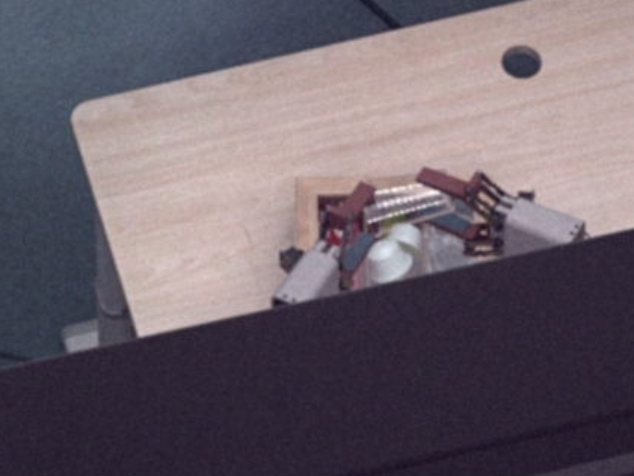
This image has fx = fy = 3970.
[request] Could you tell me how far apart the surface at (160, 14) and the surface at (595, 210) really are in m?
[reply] 1.12 meters.
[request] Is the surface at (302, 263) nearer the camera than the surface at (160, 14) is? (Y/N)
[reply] Y.
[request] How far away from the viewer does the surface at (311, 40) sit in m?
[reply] 5.65 meters.
